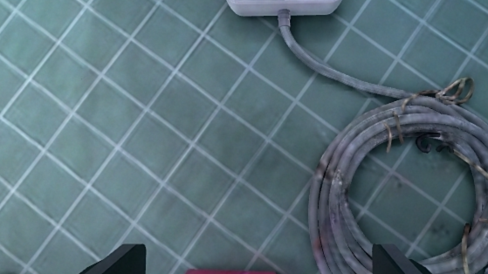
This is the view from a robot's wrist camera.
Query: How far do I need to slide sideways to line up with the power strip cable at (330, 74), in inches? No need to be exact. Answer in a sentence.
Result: The side offset from the fingertips to the power strip cable at (330, 74) works out to 2 inches to the right.
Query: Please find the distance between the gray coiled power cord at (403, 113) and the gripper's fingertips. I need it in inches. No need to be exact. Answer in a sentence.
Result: The distance from the fingertips to the gray coiled power cord at (403, 113) is 6 inches.
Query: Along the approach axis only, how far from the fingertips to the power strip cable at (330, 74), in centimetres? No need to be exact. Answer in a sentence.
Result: Moving straight along its axis, the tool tip reaches the level of the power strip cable at (330, 74) after 10 centimetres.
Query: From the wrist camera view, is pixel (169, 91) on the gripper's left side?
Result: yes
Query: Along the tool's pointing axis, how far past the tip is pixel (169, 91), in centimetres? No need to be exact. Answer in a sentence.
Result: Counting only the direction the gripper points, pixel (169, 91) is ahead of the jaw tips by 10 centimetres.
